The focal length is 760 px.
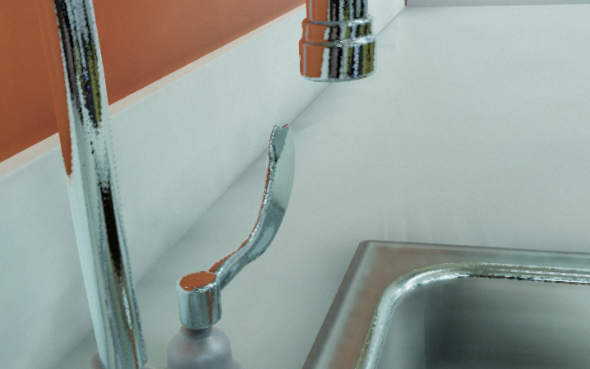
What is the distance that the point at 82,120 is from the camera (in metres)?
0.231

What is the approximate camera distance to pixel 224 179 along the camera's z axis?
59.9 cm

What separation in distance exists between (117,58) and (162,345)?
0.176 metres

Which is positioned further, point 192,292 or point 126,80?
point 126,80

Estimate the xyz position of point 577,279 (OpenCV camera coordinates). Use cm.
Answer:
(16.5, 5.6, 43.5)

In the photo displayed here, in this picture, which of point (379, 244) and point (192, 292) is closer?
point (192, 292)

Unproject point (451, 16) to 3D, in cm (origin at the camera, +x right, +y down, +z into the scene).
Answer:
(28.9, -30.9, 139.4)

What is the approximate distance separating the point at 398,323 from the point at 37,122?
226 millimetres

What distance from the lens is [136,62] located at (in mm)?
483

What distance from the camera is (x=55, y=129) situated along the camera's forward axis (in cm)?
40.0

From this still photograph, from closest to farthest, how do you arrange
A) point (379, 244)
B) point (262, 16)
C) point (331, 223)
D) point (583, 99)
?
point (379, 244) < point (331, 223) < point (262, 16) < point (583, 99)

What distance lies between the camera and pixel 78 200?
0.241 metres

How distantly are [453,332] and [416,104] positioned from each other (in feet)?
1.308

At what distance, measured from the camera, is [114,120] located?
431 millimetres

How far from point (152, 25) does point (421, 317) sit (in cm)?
25.5

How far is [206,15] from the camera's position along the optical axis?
1.928 feet

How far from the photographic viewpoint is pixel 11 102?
1.198 ft
